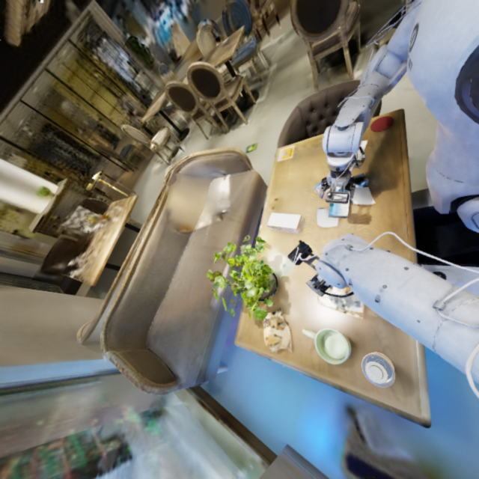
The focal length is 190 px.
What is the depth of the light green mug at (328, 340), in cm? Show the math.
Physical size ≈ 10.0 cm
Endpoints: (316, 350), (341, 332)
Size in the image = √((341 − 316)² + (350 − 332)²) = 31 px
Depth = focal length × physical size / size in the image = 190 × 10.0 / 31 = 61.3 cm
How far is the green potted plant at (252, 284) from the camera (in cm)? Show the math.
Physical size ≈ 23.8 cm
Endpoints: (231, 256), (269, 306)
Size in the image = √((269 − 231)² + (306 − 256)²) = 63 px
Depth = focal length × physical size / size in the image = 190 × 23.8 / 63 = 71.8 cm
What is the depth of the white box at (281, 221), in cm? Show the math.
Physical size ≈ 16.9 cm
Endpoints: (268, 220), (302, 224)
Size in the image = √((302 − 268)² + (224 − 220)²) = 34 px
Depth = focal length × physical size / size in the image = 190 × 16.9 / 34 = 94.4 cm
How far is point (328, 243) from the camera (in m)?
0.386
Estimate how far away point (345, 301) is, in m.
0.690
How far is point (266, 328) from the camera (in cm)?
76.9
